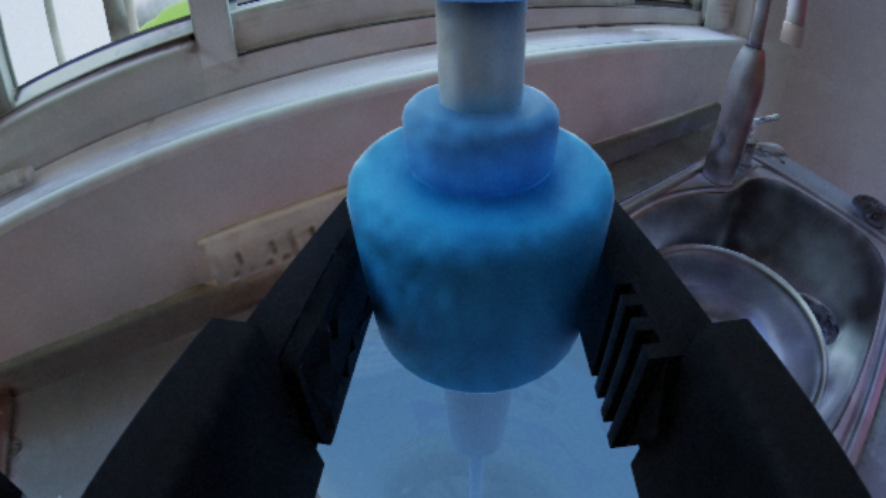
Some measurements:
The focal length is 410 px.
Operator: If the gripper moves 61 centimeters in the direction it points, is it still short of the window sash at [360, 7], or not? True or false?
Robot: false
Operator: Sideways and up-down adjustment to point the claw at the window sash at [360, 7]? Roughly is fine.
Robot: Shift 13 centimeters to the left and 6 centimeters up.
